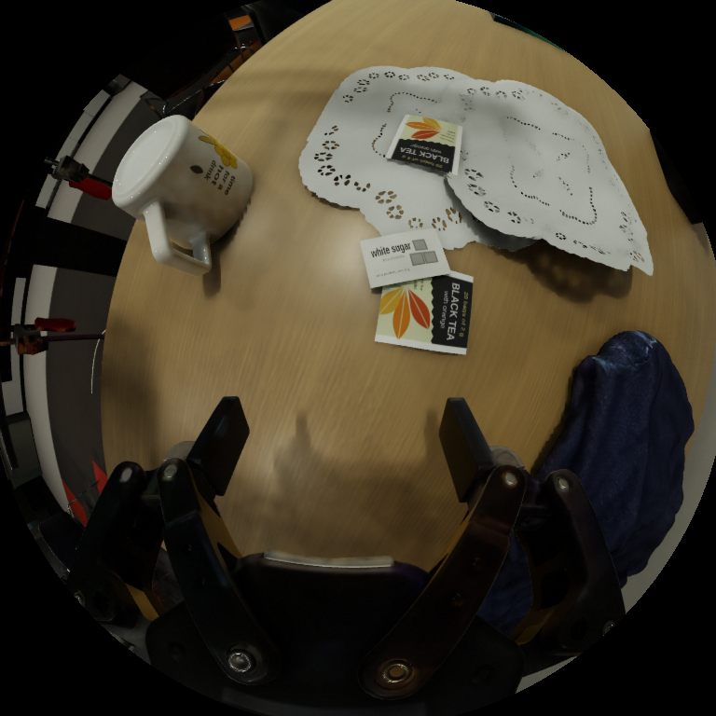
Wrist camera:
Prompt: Checking: how far is the tea packet at (438, 320) from my camera right now?
Response: 164 millimetres

Prompt: What's the straight distance from the tea packet at (438, 320) over to the white doily at (363, 117)?
Response: 192 millimetres

Prompt: How far away does the white doily at (363, 117) sit from the point where this was shot?
Response: 154 millimetres

Prompt: Tell me the distance from the camera to the white paper packet at (426, 250).
Response: 159 millimetres

Prompt: Between the white cup at (206, 193) and the point at (407, 194), which is nearer the lens?
Response: The white cup at (206, 193)

Prompt: Less than 40 millimetres from the camera: is that where the point at (480, 448) is? (yes/no)
Response: No

